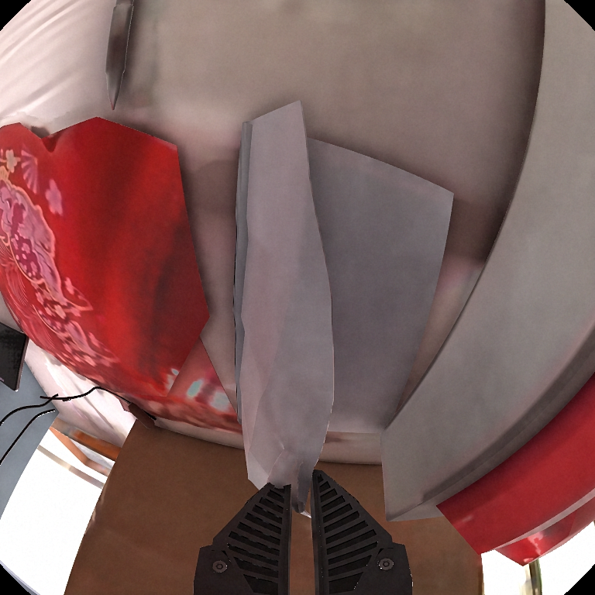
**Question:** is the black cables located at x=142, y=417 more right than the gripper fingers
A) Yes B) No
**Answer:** B

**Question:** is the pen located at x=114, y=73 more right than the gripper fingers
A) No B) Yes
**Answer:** A

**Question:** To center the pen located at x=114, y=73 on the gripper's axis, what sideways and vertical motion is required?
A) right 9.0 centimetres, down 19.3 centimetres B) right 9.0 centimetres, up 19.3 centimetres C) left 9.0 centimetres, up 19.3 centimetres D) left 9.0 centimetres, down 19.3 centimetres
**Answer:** C

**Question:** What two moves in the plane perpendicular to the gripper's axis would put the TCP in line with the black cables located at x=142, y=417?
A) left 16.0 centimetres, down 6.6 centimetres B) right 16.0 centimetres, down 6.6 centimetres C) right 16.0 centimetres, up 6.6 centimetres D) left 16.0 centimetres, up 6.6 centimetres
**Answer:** A

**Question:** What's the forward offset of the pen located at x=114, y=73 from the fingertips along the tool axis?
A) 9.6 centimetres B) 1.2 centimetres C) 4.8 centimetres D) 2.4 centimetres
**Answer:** D

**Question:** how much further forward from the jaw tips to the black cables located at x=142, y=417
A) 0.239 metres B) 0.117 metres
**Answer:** B

